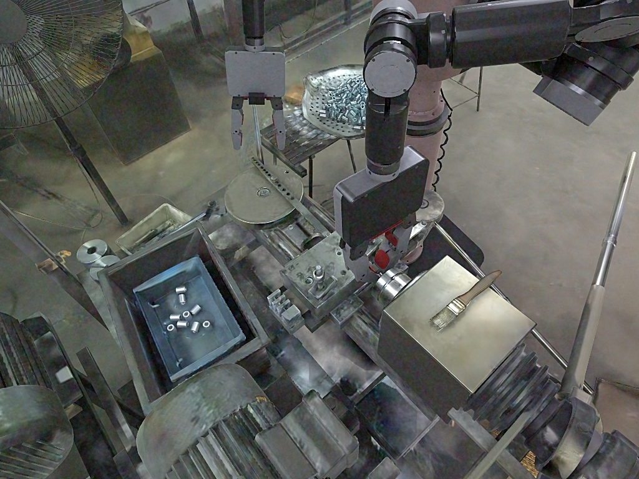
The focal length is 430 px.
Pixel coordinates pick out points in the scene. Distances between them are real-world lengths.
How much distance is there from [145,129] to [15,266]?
0.938 metres

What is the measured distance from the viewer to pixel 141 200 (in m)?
2.177

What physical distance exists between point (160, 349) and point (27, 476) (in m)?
0.278

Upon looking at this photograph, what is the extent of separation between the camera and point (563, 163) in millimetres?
2197

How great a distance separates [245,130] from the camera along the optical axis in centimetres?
251.2

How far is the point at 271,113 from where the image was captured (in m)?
2.588

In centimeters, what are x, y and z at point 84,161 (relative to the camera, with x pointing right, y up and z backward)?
(-94.4, 31.5, -171.6)

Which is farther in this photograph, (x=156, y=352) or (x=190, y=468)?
(x=156, y=352)

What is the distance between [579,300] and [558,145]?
0.945 meters

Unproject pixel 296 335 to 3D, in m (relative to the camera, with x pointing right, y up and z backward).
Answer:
(-0.052, -0.220, -0.975)

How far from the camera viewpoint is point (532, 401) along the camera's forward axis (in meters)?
0.604

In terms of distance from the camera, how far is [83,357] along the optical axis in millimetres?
982

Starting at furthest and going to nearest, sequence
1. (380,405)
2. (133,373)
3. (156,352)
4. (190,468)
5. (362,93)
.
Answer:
(362,93), (156,352), (380,405), (133,373), (190,468)

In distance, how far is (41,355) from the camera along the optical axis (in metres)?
0.896

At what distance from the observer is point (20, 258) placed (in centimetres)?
204.4

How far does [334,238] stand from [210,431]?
1.435ft

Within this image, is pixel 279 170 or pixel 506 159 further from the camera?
pixel 506 159
